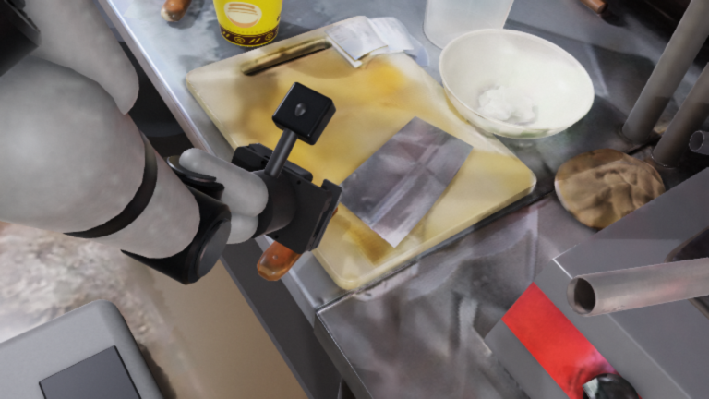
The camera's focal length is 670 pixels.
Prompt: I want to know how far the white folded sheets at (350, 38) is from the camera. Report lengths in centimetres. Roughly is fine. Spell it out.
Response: Ninety-seven centimetres

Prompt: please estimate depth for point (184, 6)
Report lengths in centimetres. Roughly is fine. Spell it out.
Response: Ninety-nine centimetres

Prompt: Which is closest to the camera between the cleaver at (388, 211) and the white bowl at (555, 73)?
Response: The cleaver

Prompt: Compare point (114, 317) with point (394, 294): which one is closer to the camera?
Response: Point (394, 294)

